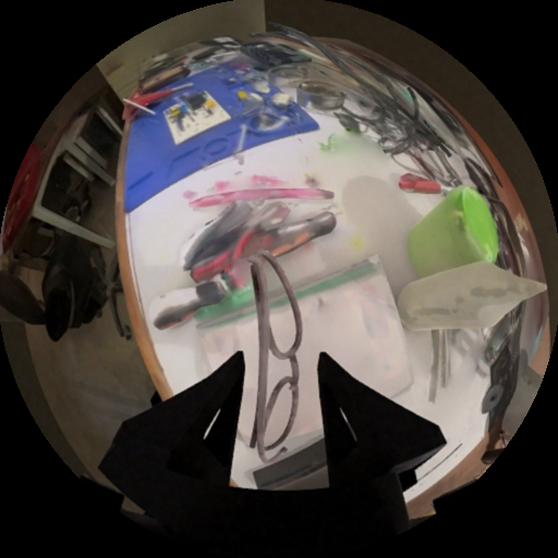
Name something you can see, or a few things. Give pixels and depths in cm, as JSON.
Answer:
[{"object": "white squeeze bottle", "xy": [473, 307], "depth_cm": 7.9}, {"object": "glasses", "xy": [263, 312], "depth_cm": 9.9}, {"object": "circuit board", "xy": [206, 116], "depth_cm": 22.5}]

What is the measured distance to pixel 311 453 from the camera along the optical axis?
0.482ft

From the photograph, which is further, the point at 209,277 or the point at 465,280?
the point at 209,277

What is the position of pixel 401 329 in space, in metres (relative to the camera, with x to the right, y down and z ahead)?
(0.124, 0.051, 0.166)

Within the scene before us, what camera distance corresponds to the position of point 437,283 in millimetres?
120

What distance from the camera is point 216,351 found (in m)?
0.169

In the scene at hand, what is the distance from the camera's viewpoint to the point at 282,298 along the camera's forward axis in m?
0.175

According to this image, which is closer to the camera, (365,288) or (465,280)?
(465,280)

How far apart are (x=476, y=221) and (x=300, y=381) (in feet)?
0.710

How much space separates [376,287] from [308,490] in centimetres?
18.0

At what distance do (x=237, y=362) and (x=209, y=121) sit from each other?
0.331m

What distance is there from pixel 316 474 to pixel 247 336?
0.570ft

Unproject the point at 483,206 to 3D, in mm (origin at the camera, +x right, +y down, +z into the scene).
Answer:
(198, -70, 104)

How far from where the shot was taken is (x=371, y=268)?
17.6cm

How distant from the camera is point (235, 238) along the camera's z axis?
182 millimetres

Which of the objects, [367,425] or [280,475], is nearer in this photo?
[367,425]

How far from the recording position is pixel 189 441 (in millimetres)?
34

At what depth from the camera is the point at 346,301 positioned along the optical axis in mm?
173
